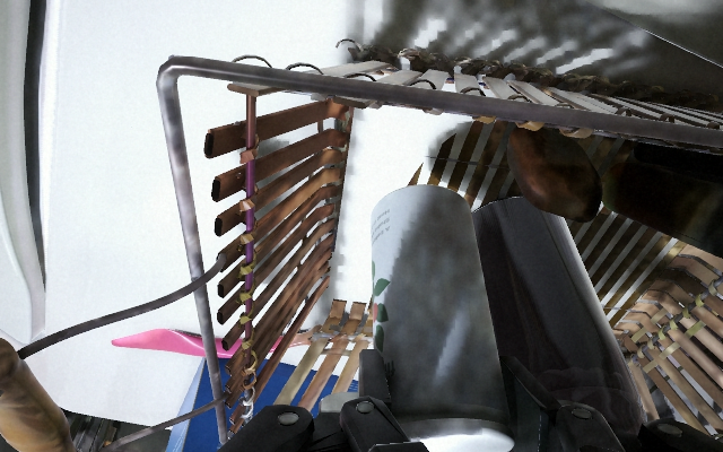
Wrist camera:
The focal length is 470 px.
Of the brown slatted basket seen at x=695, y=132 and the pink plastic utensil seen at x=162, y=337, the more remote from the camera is the pink plastic utensil.
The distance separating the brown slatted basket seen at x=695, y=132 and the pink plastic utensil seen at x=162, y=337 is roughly 14.0 inches.
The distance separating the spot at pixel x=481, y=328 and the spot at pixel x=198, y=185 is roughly 7.0 inches.
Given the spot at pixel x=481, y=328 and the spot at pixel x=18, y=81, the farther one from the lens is the spot at pixel x=18, y=81.
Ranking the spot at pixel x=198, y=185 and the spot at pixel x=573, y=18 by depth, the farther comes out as the spot at pixel x=198, y=185.
